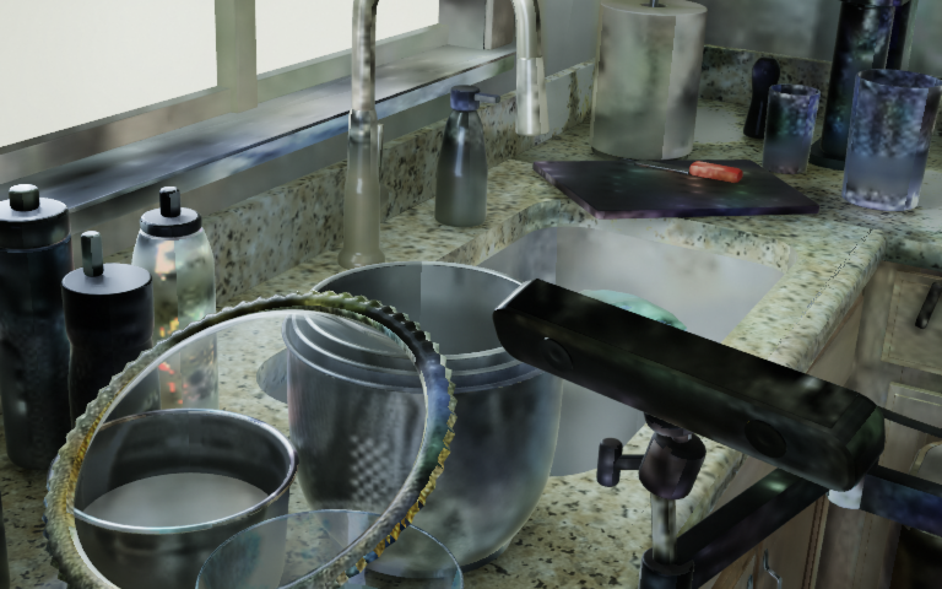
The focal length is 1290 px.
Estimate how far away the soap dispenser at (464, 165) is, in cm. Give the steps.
Real size ≈ 19.1 cm
Edge pixels: (457, 226), (474, 86)
Size in the image = sqrt((474 - 457)^2 + (226 - 86)^2) = 141 px
Distance from the camera = focal length * real size / size in the image = 1290 * 19.1 / 141 = 174.7 cm
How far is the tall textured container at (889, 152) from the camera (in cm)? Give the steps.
Real size ≈ 22.0 cm
Edge pixels: (883, 210), (900, 70)
Size in the image = sqrt((900 - 883)^2 + (210 - 70)^2) = 141 px
Distance from the camera = focal length * real size / size in the image = 1290 * 22.0 / 141 = 201.3 cm
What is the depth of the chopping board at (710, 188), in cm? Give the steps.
Real size ≈ 35.9 cm
Edge pixels: (560, 190), (794, 188)
Size in the image = sqrt((794 - 560)^2 + (190 - 188)^2) = 234 px
Distance from the camera = focal length * real size / size in the image = 1290 * 35.9 / 234 = 197.9 cm
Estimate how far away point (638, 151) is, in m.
2.05
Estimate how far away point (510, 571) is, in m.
1.01
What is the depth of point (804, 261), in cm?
169.1
